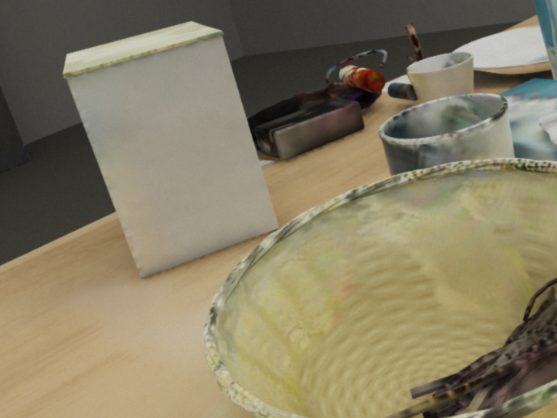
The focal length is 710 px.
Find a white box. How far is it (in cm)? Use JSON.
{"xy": [130, 105], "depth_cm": 50.0}
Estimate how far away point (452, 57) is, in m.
0.821
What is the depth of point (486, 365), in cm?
31.2
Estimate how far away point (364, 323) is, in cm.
37.3
